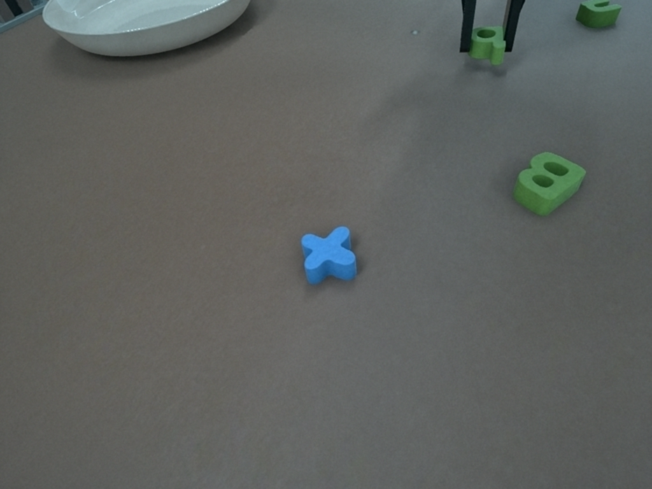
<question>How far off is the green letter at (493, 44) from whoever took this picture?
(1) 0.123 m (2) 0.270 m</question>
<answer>(2) 0.270 m</answer>
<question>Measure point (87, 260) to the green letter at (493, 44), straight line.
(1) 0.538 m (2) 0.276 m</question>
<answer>(2) 0.276 m</answer>
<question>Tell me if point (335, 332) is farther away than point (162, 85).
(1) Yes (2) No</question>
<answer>(2) No</answer>
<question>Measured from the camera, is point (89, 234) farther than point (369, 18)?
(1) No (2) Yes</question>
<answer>(1) No</answer>
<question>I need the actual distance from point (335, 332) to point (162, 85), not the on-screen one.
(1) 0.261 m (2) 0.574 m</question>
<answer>(1) 0.261 m</answer>
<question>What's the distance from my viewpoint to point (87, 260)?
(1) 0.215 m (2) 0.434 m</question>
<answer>(1) 0.215 m</answer>
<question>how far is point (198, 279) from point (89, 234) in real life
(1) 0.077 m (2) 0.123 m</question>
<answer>(1) 0.077 m</answer>
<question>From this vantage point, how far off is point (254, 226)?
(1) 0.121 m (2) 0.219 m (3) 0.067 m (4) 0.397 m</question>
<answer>(2) 0.219 m</answer>
